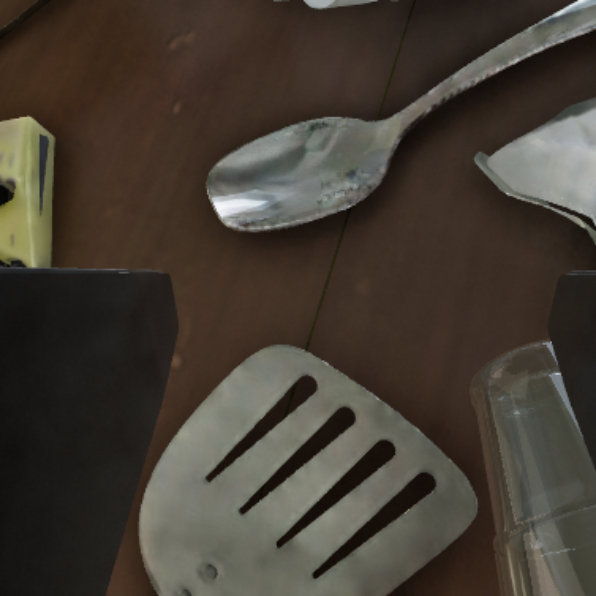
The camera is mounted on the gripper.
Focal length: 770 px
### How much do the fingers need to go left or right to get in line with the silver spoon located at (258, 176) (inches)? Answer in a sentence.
I'd say 1.2 inches left.

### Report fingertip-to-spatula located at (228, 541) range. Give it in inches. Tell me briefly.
5.0 inches in a straight line.

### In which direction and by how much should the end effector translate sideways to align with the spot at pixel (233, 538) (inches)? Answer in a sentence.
That's 1.3 inches left.

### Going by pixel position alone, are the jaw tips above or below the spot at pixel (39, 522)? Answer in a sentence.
The jaw tips appear above the spot at pixel (39, 522) in the photo.

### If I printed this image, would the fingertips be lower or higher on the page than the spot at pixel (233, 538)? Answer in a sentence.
The fingertips are higher in the image.

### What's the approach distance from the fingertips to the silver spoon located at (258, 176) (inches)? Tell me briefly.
5.1 inches along the approach axis.

